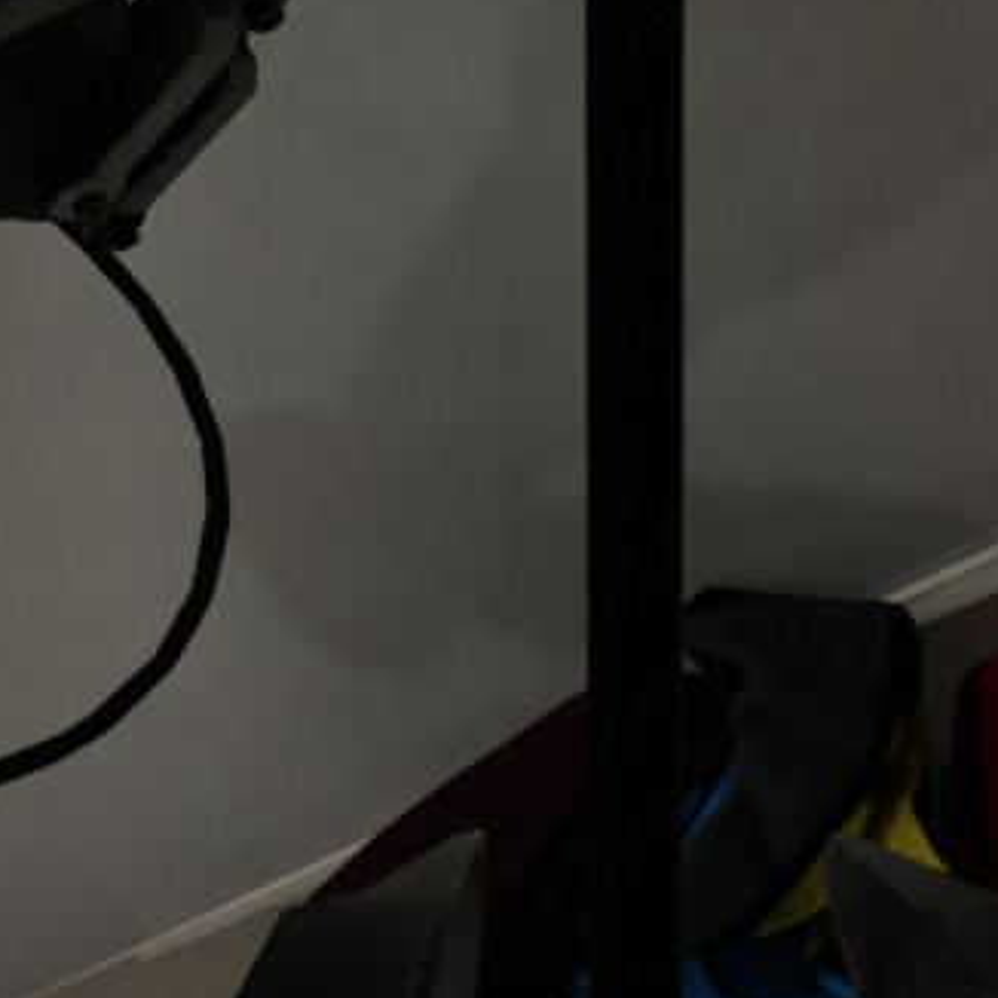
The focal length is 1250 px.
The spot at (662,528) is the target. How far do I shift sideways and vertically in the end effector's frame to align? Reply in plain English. In the gripper's own frame, pointing the fingers straight at the spot at (662,528) calls for a shift of 0.1 centimeters to the right and 3.3 centimeters up.
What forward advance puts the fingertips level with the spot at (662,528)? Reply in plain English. The approach depth from the fingertips to the spot at (662,528) is about 0.5 centimeters.
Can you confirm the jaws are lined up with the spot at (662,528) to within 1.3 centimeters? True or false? false
